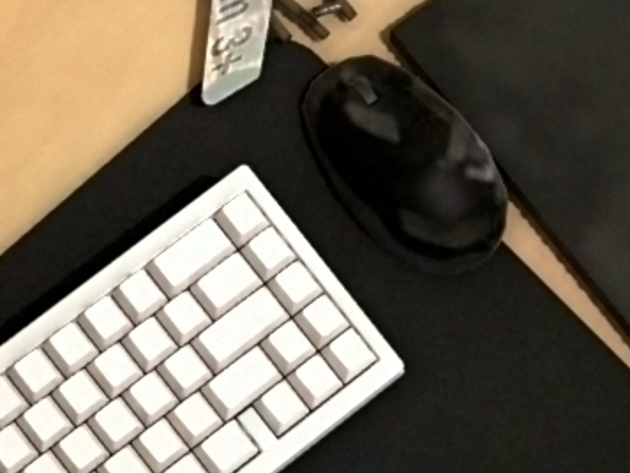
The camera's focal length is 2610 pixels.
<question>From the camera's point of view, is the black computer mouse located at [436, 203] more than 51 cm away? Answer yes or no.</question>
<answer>Yes.</answer>
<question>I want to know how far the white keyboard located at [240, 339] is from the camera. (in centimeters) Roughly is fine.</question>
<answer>Approx. 114 cm.</answer>
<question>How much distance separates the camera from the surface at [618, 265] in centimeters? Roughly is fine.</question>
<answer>Approx. 118 cm.</answer>
